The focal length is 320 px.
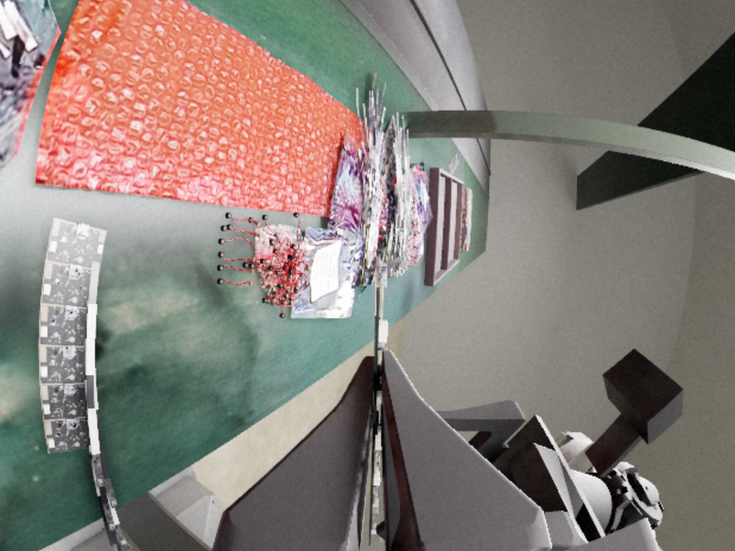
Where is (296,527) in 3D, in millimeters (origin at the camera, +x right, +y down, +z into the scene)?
(-10, 35, 34)

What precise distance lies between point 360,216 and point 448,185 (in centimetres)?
57.1

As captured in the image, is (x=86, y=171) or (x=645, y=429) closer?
(x=645, y=429)

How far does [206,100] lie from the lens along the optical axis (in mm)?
179

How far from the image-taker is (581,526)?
3.73 inches

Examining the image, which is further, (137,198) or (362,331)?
(362,331)

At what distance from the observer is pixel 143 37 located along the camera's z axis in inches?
4.75

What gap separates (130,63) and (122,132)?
0.144 ft

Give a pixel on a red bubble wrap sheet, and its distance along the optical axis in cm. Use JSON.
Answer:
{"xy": [160, 70], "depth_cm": 14.1}

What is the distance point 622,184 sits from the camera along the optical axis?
1249mm

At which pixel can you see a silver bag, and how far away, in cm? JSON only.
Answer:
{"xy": [330, 293], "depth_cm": 36.5}

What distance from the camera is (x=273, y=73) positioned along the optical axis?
0.23 m

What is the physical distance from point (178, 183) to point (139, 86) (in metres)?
0.07

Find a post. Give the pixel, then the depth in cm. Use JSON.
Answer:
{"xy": [680, 156], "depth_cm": 31.4}

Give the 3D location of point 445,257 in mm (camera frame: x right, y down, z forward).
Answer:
(231, -54, 925)

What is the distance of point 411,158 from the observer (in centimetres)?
60.1

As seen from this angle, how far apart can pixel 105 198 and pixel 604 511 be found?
34.6 centimetres

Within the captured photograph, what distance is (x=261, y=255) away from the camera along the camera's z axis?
0.857 feet

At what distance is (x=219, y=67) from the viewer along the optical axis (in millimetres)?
180

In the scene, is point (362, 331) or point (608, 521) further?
point (362, 331)
